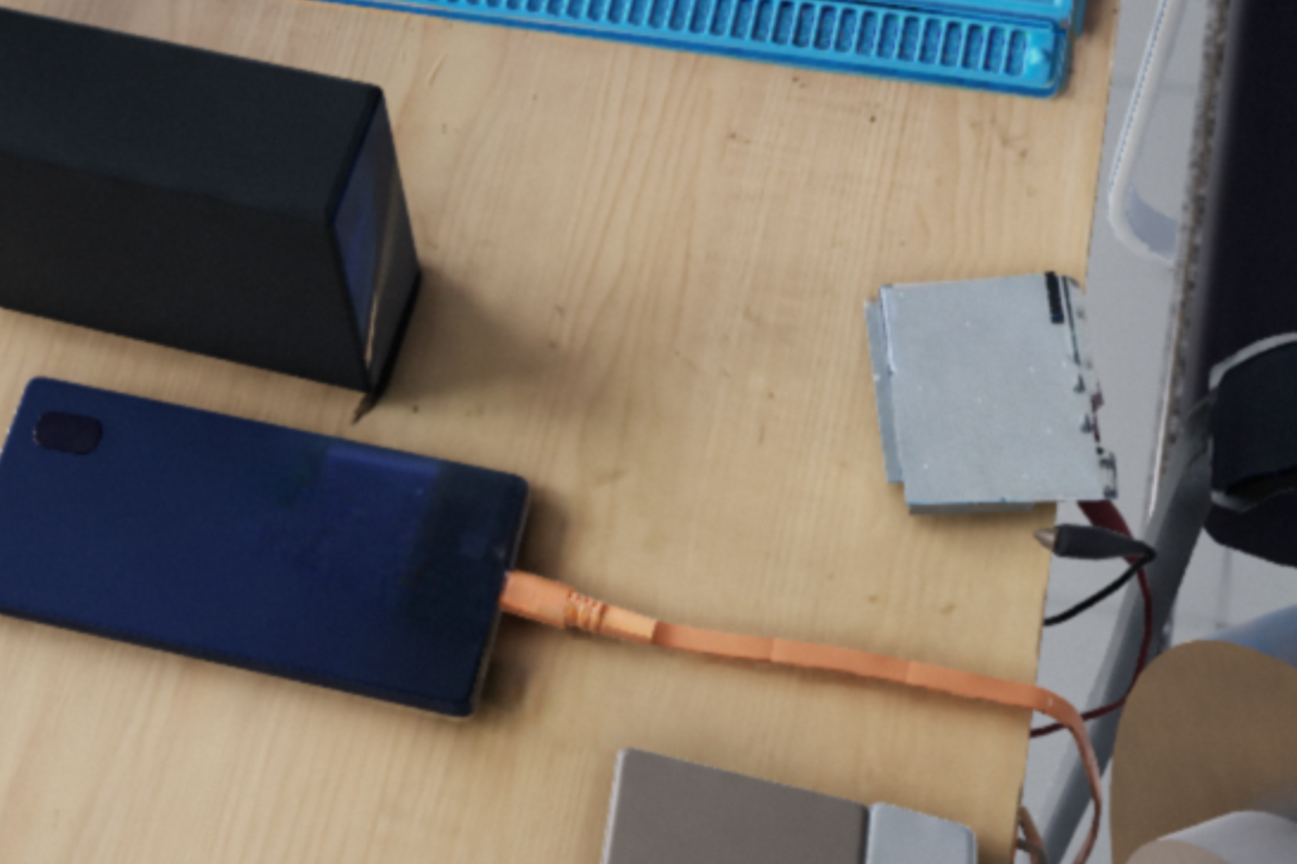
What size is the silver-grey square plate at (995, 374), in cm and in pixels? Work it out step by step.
Real size: about 6.2 cm
Edge pixels: (876, 408), (1096, 380)
Apparent size = sqrt((1096 - 876)^2 + (408 - 380)^2) = 222 px
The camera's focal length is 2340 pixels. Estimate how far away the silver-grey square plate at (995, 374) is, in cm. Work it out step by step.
Depth = focal length * real size / apparent size = 2340 * 6.2 / 222 = 65.4 cm
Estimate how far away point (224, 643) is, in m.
0.644
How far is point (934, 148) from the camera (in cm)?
70.5
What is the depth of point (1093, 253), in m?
1.547
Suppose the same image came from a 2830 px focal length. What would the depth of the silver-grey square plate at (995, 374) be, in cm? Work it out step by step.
Depth = focal length * real size / apparent size = 2830 * 6.2 / 222 = 79.0 cm
